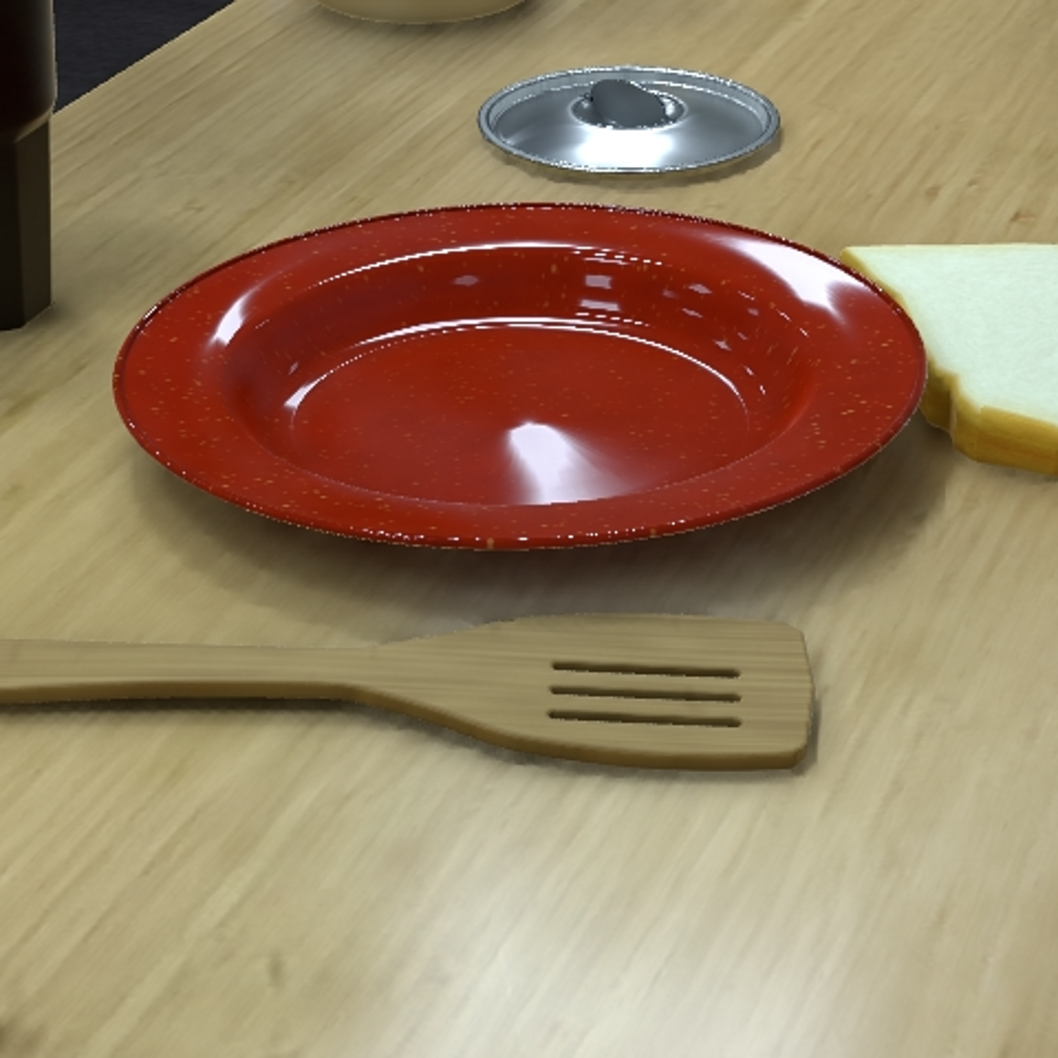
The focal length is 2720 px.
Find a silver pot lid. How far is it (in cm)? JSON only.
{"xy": [549, 106], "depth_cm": 110.7}
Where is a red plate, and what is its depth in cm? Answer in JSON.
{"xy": [446, 408], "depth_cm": 87.9}
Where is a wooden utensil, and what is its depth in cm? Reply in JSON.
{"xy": [563, 710], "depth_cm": 71.3}
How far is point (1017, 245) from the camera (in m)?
0.947
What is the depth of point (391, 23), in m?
1.227
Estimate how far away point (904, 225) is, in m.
1.017
